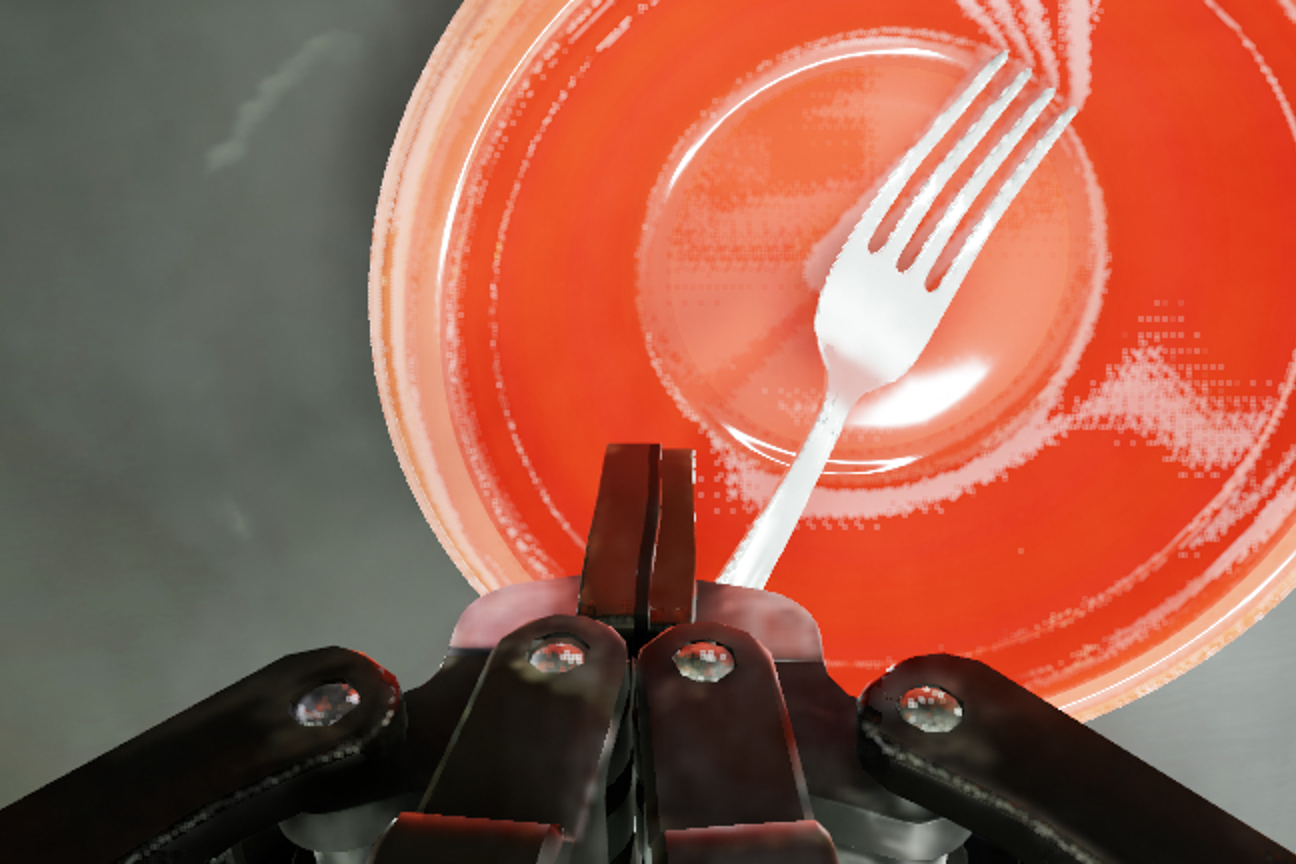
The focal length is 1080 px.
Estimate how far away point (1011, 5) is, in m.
0.18
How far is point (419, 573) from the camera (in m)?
0.26
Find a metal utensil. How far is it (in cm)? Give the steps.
Location: (861, 349)
Opposite edges: (822, 290), (919, 354)
Apparent span = sqrt((919 - 822)^2 + (354 - 290)^2) = 116 px
Actual span: about 2.4 cm
Distance from the camera = focal length * actual span / apparent span = 1080 * 2.4 / 116 = 22.3 cm
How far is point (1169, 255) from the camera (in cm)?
20.5
